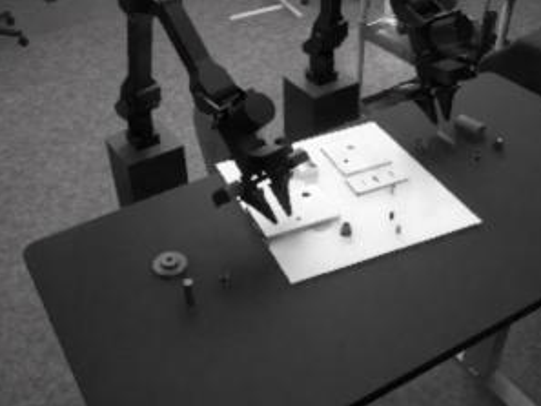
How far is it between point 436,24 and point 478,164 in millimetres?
298

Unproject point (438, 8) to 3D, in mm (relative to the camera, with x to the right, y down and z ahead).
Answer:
(343, -402, 1355)

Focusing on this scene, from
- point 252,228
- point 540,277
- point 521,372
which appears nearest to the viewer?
point 540,277

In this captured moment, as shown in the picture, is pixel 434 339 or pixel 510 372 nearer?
pixel 434 339

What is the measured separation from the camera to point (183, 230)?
122.3 cm

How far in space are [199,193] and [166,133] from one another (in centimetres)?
25.1

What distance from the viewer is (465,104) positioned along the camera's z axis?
5.073 feet

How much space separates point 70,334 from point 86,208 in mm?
1560

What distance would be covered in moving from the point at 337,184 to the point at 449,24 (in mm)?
379

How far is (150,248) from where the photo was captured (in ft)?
3.887

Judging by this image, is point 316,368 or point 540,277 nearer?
point 316,368

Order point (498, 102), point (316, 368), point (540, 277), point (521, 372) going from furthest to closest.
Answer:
point (521, 372) > point (498, 102) > point (540, 277) > point (316, 368)

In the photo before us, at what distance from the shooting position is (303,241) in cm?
118.3

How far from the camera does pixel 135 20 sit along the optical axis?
46.91 inches

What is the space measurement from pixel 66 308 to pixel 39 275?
0.344 feet

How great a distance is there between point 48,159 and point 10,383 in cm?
118.7

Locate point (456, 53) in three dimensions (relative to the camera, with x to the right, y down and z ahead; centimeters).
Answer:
(68.1, -55.2, 243.6)

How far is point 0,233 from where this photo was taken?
7.922 ft

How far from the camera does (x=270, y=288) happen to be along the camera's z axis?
3.618 feet

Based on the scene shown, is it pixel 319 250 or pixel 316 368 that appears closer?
pixel 316 368

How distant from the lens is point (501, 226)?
121.4 cm

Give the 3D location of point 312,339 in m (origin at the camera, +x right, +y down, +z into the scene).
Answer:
(0.064, 0.213, 1.018)

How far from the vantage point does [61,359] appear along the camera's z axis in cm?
195.5
